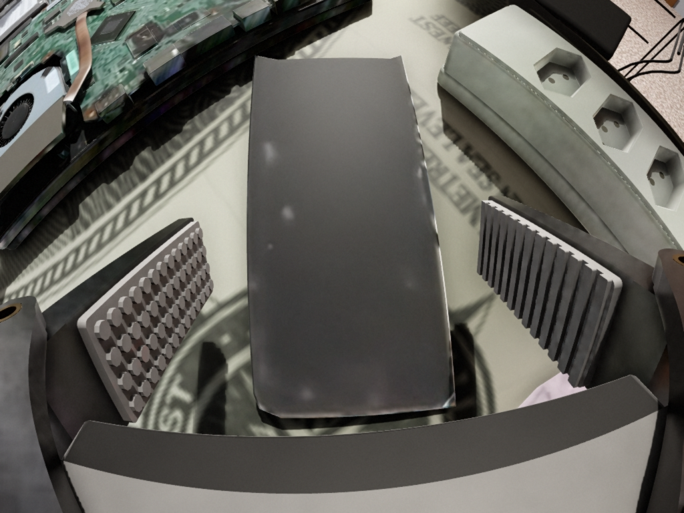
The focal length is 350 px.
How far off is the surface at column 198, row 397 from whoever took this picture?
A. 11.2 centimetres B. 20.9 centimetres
A.
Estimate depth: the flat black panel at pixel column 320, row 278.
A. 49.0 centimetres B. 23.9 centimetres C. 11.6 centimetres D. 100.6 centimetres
C.
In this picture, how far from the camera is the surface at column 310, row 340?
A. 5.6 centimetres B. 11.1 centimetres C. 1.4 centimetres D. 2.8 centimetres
B.
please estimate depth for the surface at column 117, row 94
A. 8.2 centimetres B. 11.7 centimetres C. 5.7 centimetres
B.
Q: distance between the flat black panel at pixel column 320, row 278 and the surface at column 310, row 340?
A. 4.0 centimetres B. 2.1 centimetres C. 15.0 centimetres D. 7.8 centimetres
B.
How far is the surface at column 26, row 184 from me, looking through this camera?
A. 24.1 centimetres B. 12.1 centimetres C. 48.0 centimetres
B.
